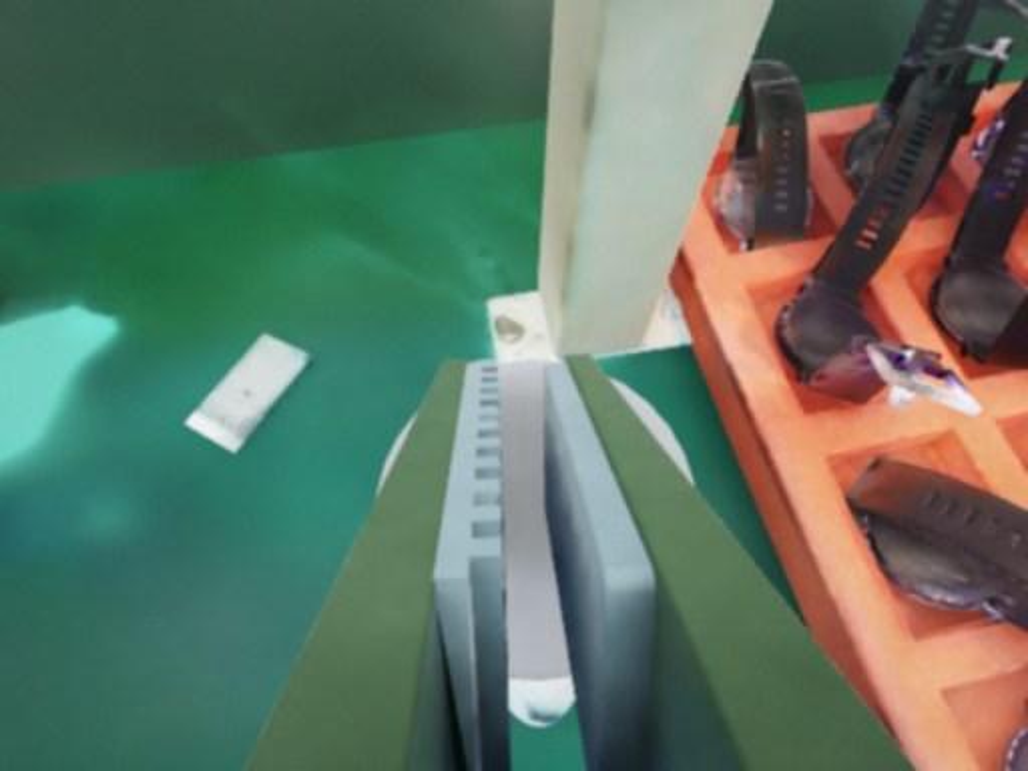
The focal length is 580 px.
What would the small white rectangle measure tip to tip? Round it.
5cm

